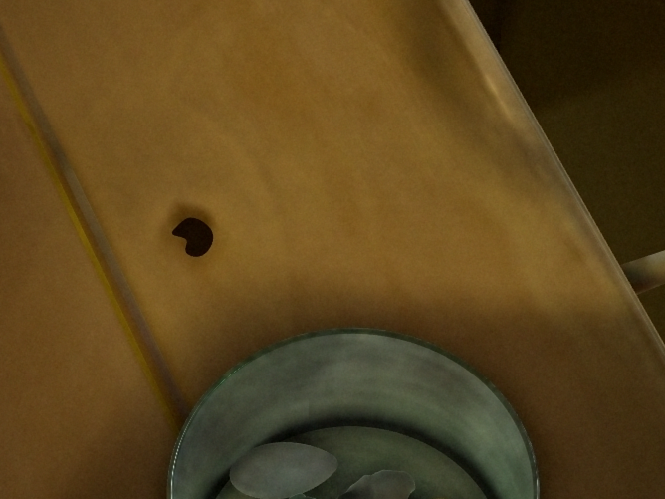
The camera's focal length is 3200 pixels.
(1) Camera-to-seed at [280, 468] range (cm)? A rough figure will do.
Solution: 56 centimetres
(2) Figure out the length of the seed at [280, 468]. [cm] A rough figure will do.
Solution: 2 centimetres
